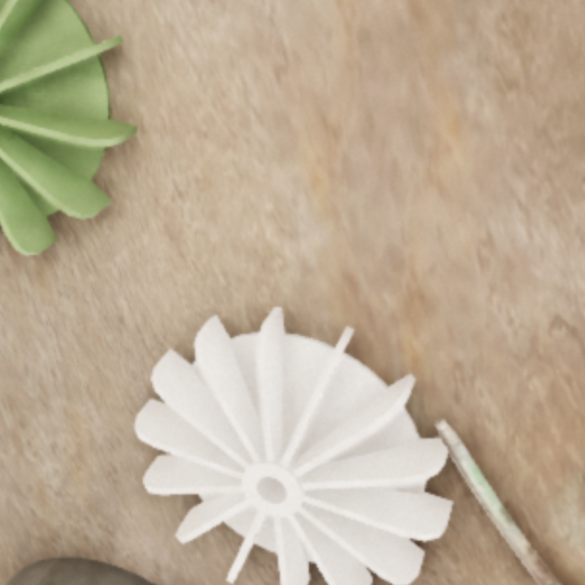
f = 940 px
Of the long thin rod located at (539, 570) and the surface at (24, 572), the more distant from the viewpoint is the surface at (24, 572).
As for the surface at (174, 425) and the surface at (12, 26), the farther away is the surface at (174, 425).
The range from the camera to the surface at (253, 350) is 30.6 centimeters.
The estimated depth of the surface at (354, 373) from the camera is 29.9 centimeters.
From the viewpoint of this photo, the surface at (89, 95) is 28.4 centimeters away.
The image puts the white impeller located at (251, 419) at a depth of 30.6 centimeters.
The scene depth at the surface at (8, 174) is 29.9 centimeters.
